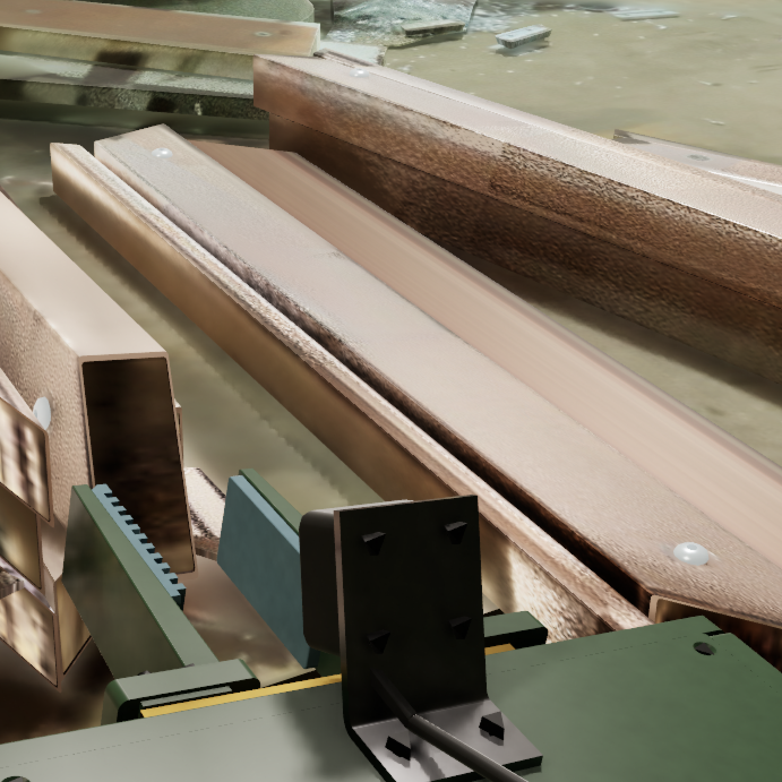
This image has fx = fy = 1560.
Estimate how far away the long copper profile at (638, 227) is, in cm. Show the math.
Actual size ≈ 6.2 cm
Edges: (604, 310), (668, 158)
Apparent size = sqrt((668 - 604)^2 + (310 - 158)^2) = 165 px
Distance = focal length * actual size / apparent size = 1560 * 6.2 / 165 = 58.6 cm
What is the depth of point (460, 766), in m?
0.246
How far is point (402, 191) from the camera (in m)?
0.625
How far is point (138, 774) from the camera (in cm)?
23.3
